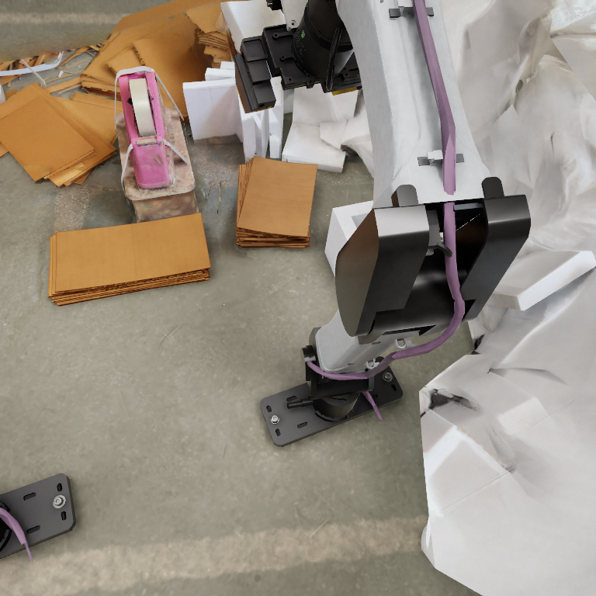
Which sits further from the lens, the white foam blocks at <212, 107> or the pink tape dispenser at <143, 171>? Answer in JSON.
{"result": "white foam blocks"}
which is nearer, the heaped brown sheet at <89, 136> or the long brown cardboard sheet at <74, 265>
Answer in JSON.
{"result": "long brown cardboard sheet"}
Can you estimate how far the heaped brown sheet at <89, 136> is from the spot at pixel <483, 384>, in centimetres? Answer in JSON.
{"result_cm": 85.2}
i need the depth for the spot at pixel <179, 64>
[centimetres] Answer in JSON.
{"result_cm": 100.8}
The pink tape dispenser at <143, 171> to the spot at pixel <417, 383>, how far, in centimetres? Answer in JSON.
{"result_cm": 54.8}
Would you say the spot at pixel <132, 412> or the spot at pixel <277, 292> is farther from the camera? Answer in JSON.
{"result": "spot at pixel <277, 292>"}
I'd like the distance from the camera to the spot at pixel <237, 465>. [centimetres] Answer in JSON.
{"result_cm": 64.9}
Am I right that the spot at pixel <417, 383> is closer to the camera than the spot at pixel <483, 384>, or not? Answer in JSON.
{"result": false}
